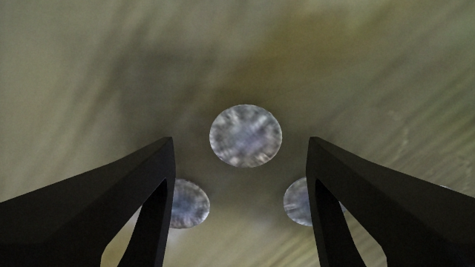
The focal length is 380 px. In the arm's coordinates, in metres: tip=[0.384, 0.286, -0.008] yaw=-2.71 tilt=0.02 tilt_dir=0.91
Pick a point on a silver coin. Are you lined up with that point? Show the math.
Silver coin: at (240, 142)
Where the gripper would land: (241, 137)
Error right in the image ≈ 0.000 m
Error up in the image ≈ -0.002 m
Image right, in the arm's axes = (cos(yaw), sin(yaw)) = (cos(-2.71), sin(-2.71)) = (-0.908, -0.418)
Image up, in the arm's axes = (-sin(yaw), cos(yaw)) = (0.418, -0.908)
Move = error right · image right + error up · image up = 0.000 · (-0.908, -0.418) + (-0.002) · (0.418, -0.908) = (-0.001, 0.002) m
Goal = tip + move = (0.384, 0.286) + (-0.001, 0.002) = (0.383, 0.288) m
Distance to move = √((-0.001)² + 0.002²) = 0.002 m
Lined up (within 0.02 m)? 0.002 < 0.02, so yes
